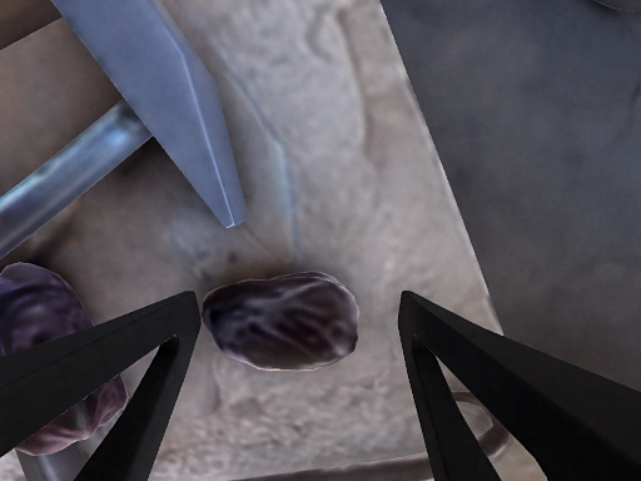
Q: How far sideways must you move the gripper to be aligned with the point at (371,206)? Answer in meters. Digits only. Count right as positive.
A: 0.026
Q: How far the fingers are from the point at (113,181)? Answer in meters. Digits only.
A: 0.081
Q: Am I supposed to move up or down in my camera frame to point at the point at (314,187)?
A: up
Q: Project the fingertip-to-point at (371,206) vector onto the approach axis: how long is it? Answer in meters. Digits only.
A: 0.023
Q: Along the approach axis only, how far from the fingertips to the point at (314,187)? Answer in meters. Digits only.
A: 0.025
Q: For the point at (314,187), what's the left/right correction for the gripper? Answer in meters. Digits only. Use signs: + is right.
A: 0.005
Q: Up-down offset from the TCP line to the point at (371,206), per the wrist camera? Answer in meters. Digits only. Positive means down.
A: -0.028
